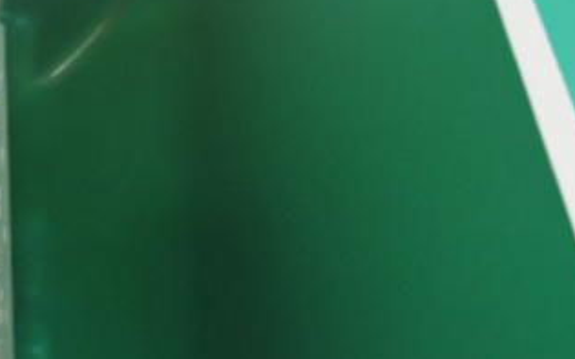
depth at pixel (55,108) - 30.8 inches
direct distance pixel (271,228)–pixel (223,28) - 8.2 inches
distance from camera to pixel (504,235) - 30.9 inches
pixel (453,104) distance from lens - 34.6 inches
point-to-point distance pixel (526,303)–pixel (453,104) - 7.6 inches
